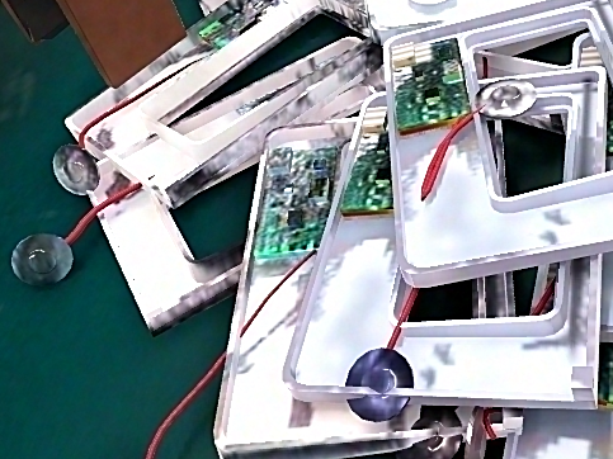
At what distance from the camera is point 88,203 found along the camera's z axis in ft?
0.826

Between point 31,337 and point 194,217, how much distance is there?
0.173 feet

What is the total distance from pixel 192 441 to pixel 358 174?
0.249 feet

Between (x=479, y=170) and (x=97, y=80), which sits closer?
(x=479, y=170)

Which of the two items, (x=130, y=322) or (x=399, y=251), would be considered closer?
(x=399, y=251)

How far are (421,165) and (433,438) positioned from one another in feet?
0.216

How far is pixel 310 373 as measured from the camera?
0.585 ft

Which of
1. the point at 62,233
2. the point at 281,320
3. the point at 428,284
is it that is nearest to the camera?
the point at 428,284

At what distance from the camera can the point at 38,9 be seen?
0.853 ft

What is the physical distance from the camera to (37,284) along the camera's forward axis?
9.03 inches

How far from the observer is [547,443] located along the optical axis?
16.3 centimetres

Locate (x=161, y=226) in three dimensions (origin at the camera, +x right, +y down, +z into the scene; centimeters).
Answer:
(-4.0, -0.1, 23.5)

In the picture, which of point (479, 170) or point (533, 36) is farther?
point (533, 36)

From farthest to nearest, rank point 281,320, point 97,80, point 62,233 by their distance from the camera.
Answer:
1. point 97,80
2. point 62,233
3. point 281,320

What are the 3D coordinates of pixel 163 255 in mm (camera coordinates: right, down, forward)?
(-38, 7, 228)

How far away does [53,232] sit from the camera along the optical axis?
24.6 cm

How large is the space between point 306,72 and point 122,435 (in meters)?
0.127

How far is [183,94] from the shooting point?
0.266 metres

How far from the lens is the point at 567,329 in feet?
0.532

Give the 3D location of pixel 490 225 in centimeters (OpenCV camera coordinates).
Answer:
(3.9, -0.1, 17.7)

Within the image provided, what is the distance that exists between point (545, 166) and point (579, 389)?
8.6 cm

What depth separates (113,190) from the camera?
0.249 m
